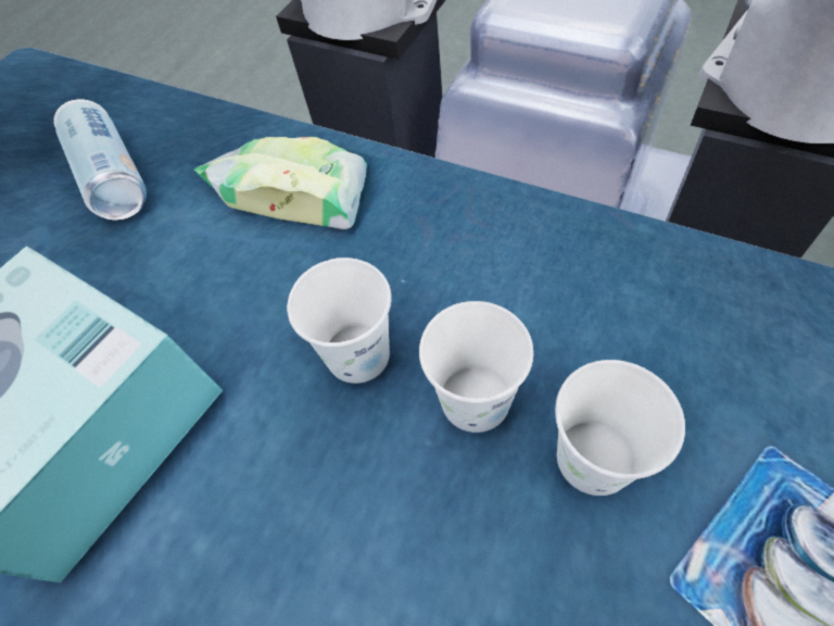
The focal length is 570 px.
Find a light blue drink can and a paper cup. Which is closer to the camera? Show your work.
Light blue drink can: pixel (105, 179), depth ≈ 52.6 cm
Paper cup: pixel (639, 415), depth ≈ 37.1 cm
Depths: 37.1 < 52.6
Closer to the camera: paper cup
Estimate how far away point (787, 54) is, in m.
0.483
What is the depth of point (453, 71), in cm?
184.4
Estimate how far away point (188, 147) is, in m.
0.619
